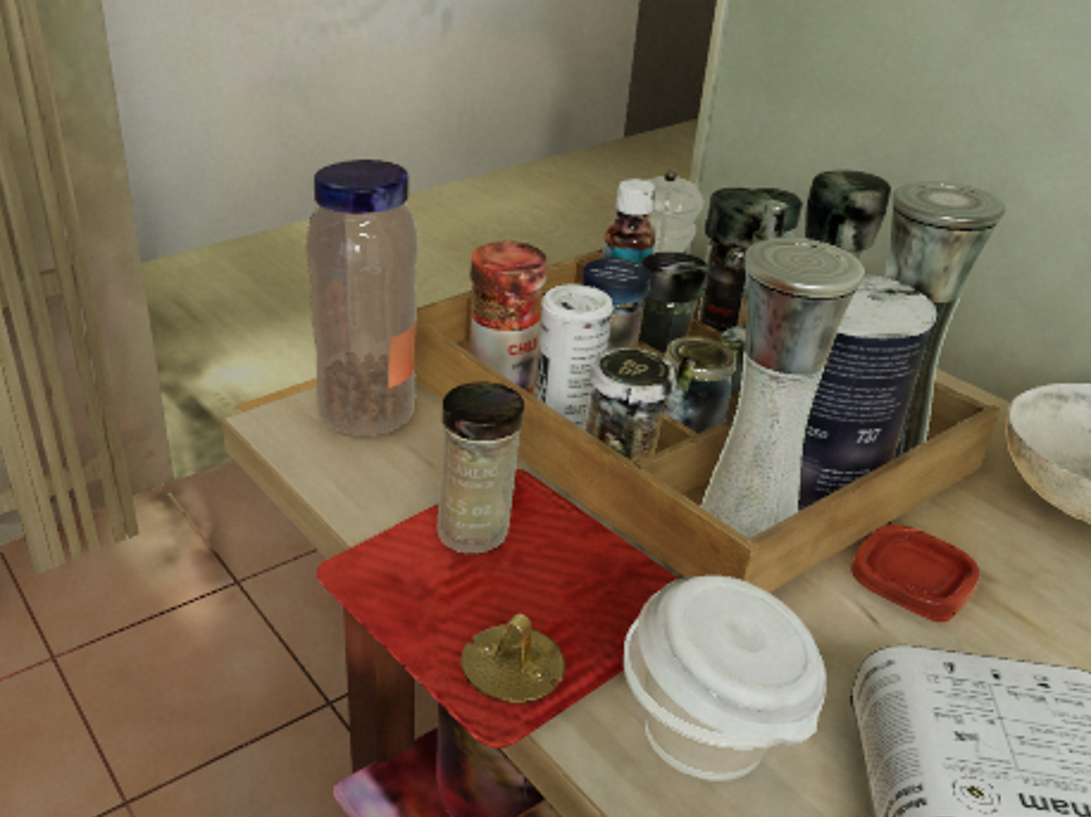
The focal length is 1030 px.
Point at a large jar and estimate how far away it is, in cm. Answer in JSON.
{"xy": [368, 303], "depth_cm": 72.3}
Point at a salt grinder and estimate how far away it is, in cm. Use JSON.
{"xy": [768, 475], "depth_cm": 63.5}
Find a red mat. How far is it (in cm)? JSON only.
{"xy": [437, 587], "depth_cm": 64.7}
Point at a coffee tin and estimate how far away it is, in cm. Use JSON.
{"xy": [1025, 765], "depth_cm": 46.4}
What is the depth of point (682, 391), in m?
0.715
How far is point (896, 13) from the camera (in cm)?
80.2
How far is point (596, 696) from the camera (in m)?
0.577
